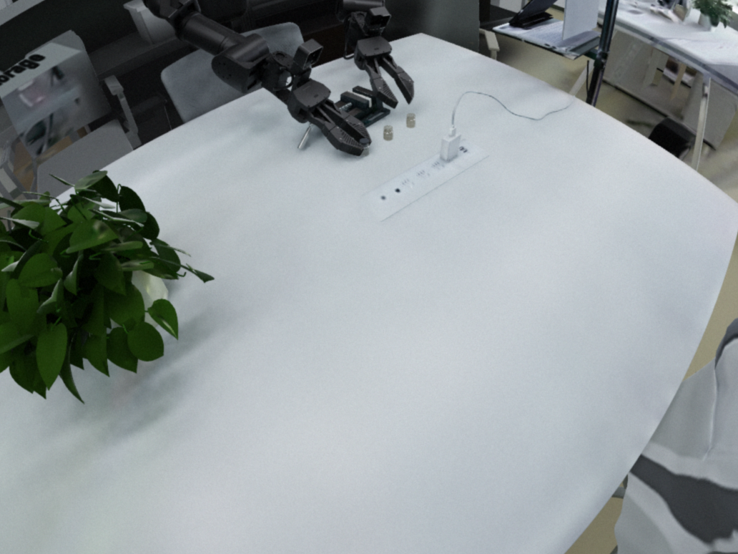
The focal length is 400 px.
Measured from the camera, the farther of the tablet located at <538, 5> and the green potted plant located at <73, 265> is the tablet.
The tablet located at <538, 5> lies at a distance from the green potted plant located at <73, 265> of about 1.383 m.
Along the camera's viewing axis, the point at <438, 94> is 0.936 m out.
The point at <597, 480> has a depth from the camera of 0.400 m.
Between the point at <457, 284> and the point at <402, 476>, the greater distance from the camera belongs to the point at <457, 284>.
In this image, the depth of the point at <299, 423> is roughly 0.469 m.
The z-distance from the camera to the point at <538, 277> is 0.589 m.
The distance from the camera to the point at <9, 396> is 0.465 m.
